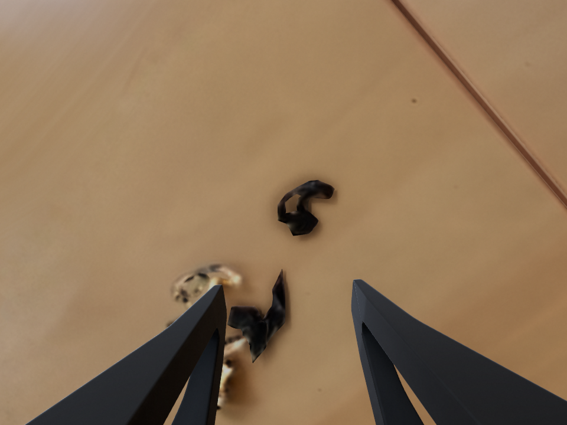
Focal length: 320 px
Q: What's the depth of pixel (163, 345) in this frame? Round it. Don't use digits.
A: seven centimetres
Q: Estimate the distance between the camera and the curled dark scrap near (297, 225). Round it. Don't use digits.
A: twenty centimetres
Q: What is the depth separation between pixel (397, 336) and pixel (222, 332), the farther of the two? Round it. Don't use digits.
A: four centimetres
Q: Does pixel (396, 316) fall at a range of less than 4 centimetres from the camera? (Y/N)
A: N
